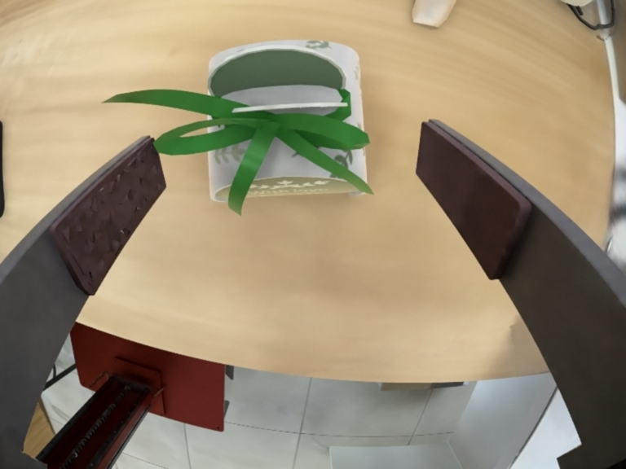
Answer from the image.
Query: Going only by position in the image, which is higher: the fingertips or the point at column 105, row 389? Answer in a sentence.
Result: In the image, the fingertips appear higher than the point at column 105, row 389.
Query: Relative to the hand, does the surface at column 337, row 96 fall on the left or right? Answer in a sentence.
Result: Measured against the claw, the surface at column 337, row 96 lies right.
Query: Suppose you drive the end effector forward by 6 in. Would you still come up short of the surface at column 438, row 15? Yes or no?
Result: no
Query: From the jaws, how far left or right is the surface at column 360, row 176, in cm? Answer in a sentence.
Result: Seen from the wrist camera, the surface at column 360, row 176 is offset from the fingertips by 2.8 cm to the right.
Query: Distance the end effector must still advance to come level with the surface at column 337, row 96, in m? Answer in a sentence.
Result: The forward offset of the surface at column 337, row 96 from the gripper's fingertips along the approach axis is 0.009 m.
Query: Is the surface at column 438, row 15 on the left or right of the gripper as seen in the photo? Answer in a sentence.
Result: In the photo, the surface at column 438, row 15 is found to the right of the gripper.
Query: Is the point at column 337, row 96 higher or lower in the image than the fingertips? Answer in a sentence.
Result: In the image, the point at column 337, row 96 appears higher than the fingertips.
